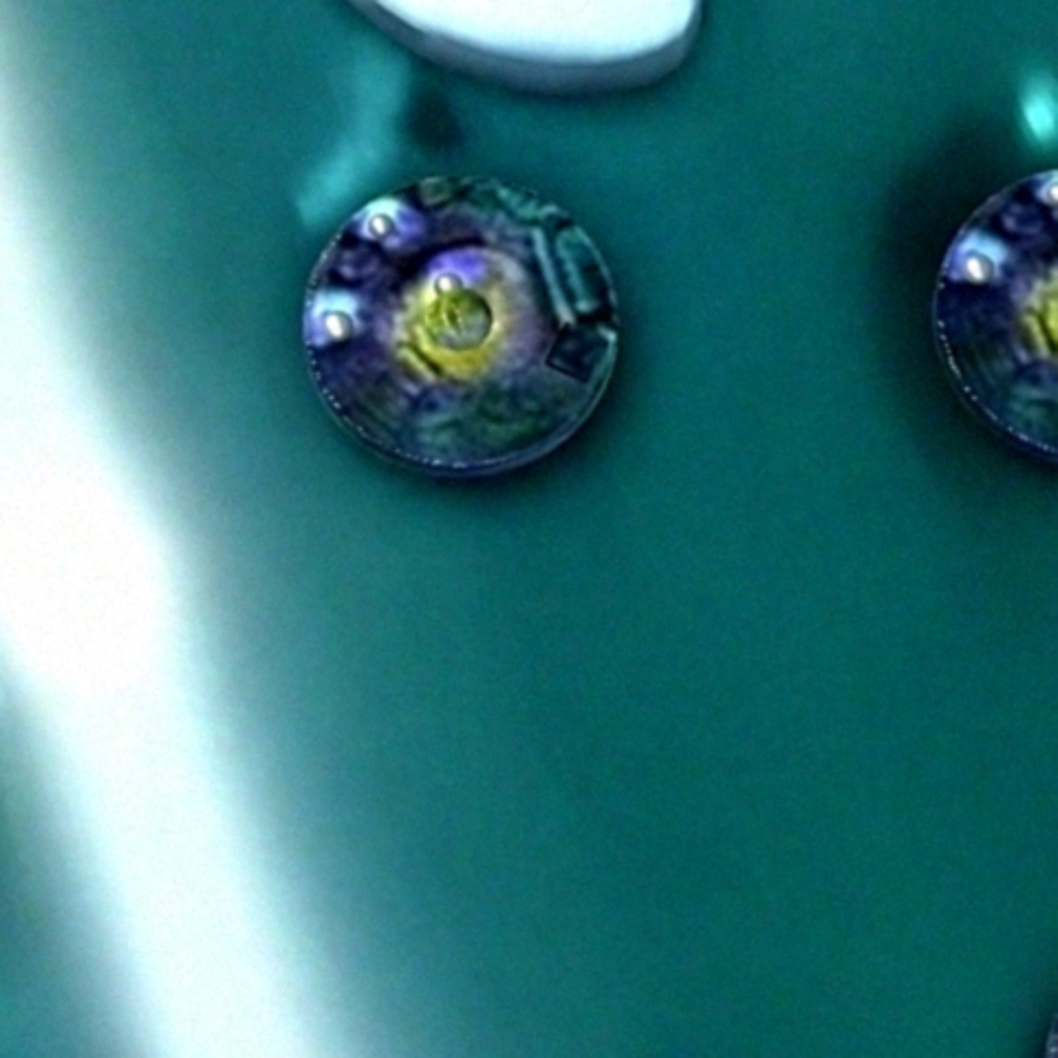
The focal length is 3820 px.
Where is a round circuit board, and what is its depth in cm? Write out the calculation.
Pixel: (477, 384)
Edges: (302, 327), (616, 327)
Apparent size = 616 - 302 = 314 px
Physical size: about 4.0 cm
Depth = focal length * physical size / apparent size = 3820 * 4.0 / 314 = 48.7 cm
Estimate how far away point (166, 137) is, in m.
0.507
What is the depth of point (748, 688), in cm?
47.6
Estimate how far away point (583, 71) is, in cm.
49.9
